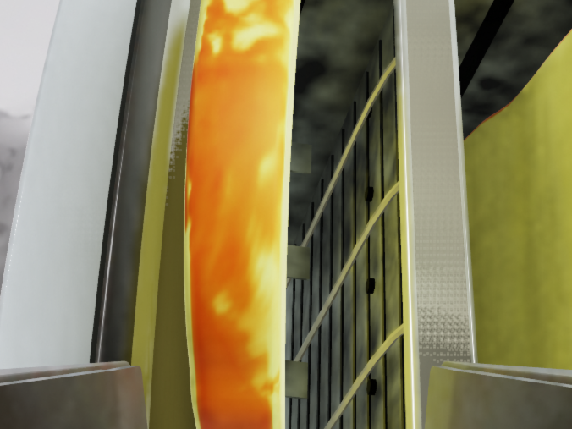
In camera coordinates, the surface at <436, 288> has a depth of 7.5 inches.
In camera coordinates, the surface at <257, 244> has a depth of 4.8 inches.
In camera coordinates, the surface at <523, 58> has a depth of 10.3 inches.
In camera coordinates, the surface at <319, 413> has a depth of 10.5 inches.
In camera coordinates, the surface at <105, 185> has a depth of 7.4 inches.
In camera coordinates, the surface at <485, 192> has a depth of 9.3 inches.
